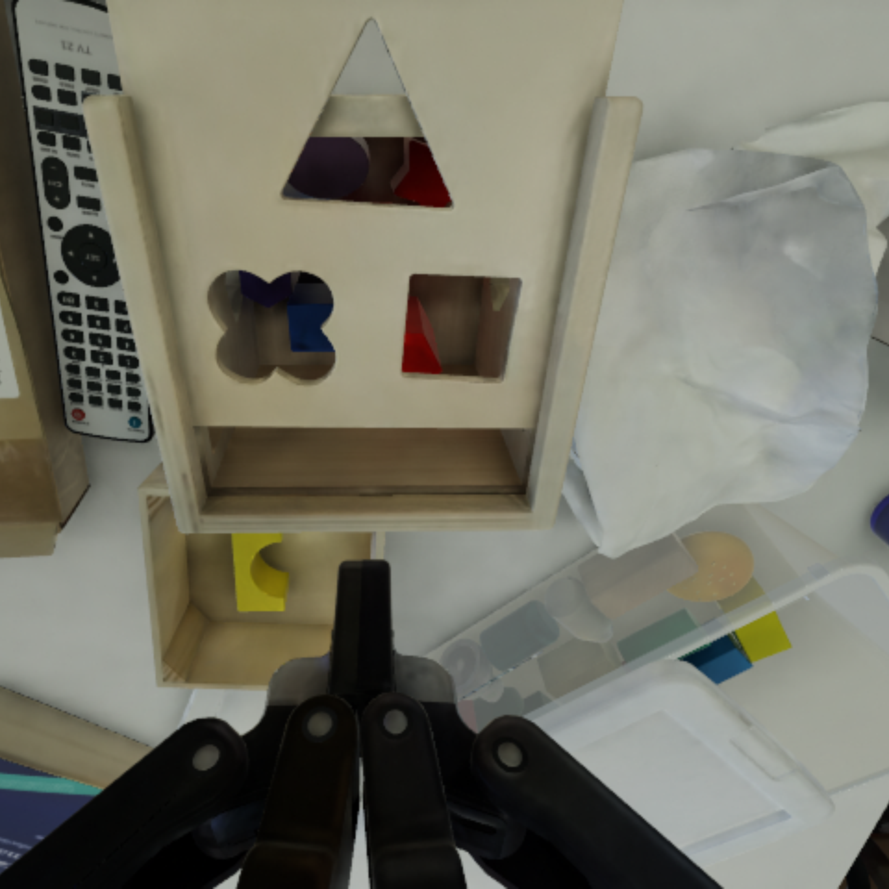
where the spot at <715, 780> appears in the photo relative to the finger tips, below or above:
Below.
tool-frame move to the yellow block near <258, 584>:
7.0 centimeters left, 15.6 centimeters down and 15.6 centimeters forward.
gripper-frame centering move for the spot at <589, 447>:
11.0 centimeters right and 4.7 centimeters down.
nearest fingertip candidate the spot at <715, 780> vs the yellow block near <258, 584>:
The yellow block near <258, 584>.
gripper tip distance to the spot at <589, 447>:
18.6 centimeters.
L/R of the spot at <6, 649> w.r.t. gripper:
Left.
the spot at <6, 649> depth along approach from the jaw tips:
20.1 centimeters.
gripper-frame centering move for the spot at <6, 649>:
29.0 centimeters left and 27.1 centimeters down.
